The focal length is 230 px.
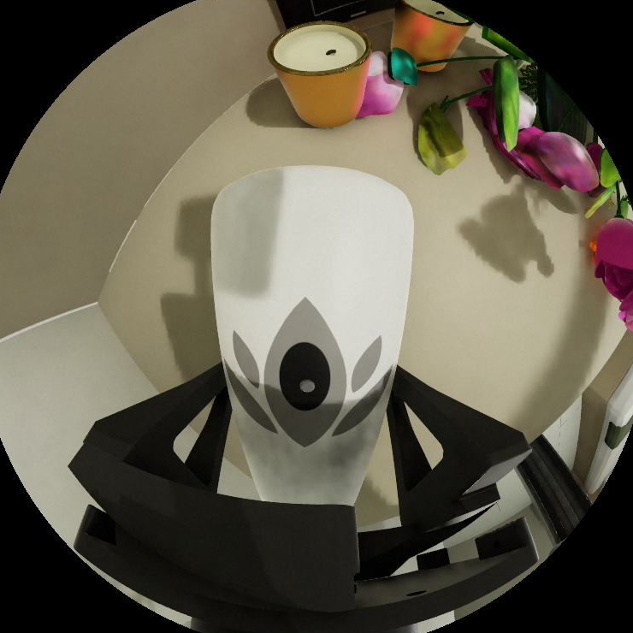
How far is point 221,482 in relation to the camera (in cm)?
19.4

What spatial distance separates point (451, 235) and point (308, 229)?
0.13 m

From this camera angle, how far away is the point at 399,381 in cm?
9.4

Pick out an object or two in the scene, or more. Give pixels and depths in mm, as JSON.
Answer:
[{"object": "gold candle", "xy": [338, 62], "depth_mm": 65}, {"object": "white air freshener", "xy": [316, 441], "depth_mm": 74}]

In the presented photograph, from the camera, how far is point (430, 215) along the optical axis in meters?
0.13

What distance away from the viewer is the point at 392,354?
73 millimetres

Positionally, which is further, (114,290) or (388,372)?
(114,290)

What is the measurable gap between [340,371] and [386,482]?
0.756 feet

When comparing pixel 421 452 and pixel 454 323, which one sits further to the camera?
pixel 454 323

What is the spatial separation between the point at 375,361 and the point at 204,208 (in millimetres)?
160

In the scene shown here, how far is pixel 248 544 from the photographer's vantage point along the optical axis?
25 millimetres

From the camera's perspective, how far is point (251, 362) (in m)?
0.07

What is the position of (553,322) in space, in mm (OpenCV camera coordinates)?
(219, 6, 135)

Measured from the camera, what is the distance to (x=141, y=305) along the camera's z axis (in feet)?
0.58

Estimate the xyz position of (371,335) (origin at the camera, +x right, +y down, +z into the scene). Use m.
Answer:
(0.016, 0.005, 0.064)

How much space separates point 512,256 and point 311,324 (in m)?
0.17

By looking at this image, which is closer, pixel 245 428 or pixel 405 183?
pixel 245 428

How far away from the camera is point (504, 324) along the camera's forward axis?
143 mm
